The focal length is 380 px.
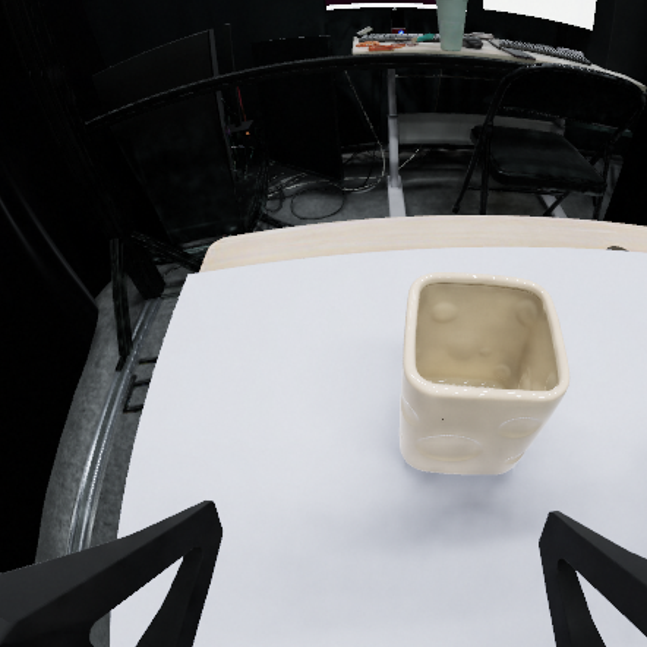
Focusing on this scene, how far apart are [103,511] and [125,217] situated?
37.49 inches

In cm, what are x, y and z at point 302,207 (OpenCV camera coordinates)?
(-10.6, -54.4, 172.3)

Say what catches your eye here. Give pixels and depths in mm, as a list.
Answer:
- folding chair [543,160]: 985 mm
- beige square cup [453,388]: 155 mm
- mint tumbler [447,13]: 781 mm

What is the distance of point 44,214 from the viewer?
1086 mm

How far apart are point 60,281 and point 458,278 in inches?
51.97

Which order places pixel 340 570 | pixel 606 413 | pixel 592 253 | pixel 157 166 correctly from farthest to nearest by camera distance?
pixel 157 166 → pixel 592 253 → pixel 606 413 → pixel 340 570

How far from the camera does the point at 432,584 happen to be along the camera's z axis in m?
0.187

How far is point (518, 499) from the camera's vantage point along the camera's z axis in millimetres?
211

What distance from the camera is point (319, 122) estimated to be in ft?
5.401

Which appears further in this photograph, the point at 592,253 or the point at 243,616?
the point at 592,253

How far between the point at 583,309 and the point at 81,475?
1.327m

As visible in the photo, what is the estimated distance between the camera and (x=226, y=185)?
139.2cm

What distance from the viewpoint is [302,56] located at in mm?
1442

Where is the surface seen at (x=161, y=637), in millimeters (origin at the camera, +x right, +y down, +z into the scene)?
(-47, 79, 69)

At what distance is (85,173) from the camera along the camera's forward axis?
3.247ft

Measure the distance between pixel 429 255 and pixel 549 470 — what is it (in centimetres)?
24.8

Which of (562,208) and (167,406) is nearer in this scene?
(167,406)

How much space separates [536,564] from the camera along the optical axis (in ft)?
0.588
